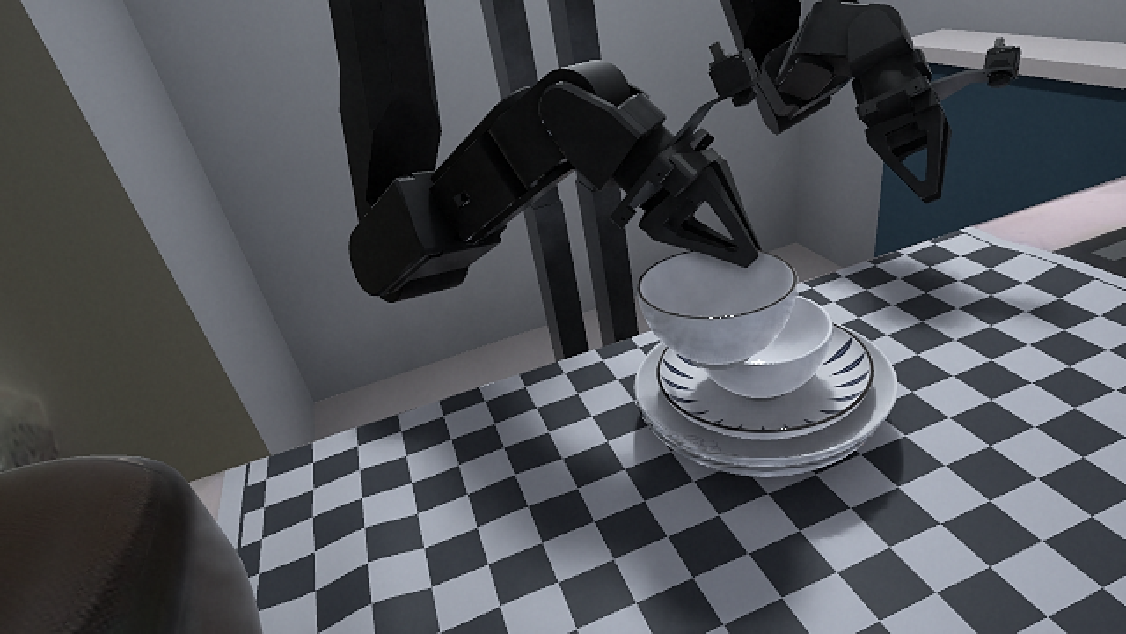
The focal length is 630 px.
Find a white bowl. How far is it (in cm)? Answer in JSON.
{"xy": [755, 303], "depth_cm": 48.5}
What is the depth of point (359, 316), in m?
2.182
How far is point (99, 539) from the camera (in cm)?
26.7
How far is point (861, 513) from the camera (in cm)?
46.9
